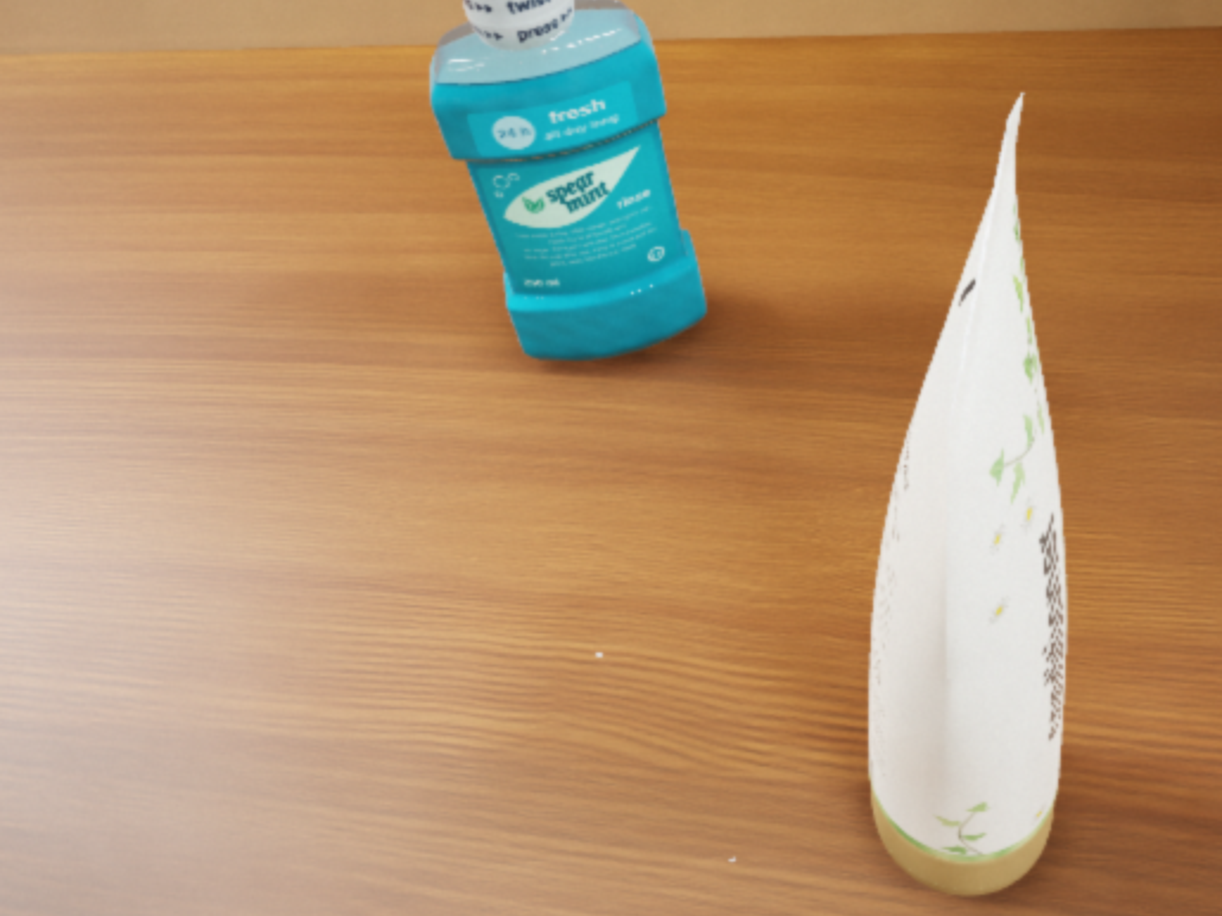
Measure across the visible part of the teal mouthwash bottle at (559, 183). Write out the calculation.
True size ≈ 6.6 cm
Endpoints: (479, 203), (666, 159)
Apparent size = √((666 - 479)² + (203 - 159)²) = 192 px
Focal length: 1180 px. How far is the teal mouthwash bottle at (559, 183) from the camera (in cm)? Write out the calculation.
Depth = focal length · true size / apparent size = 1180 · 6.6 / 192 = 40.6 cm
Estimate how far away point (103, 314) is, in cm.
50.5
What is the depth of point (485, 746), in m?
0.35
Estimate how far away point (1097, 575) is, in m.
0.37
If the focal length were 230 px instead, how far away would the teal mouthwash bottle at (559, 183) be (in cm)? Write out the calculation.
Depth = focal length · true size / apparent size = 230 · 6.6 / 192 = 7.9 cm
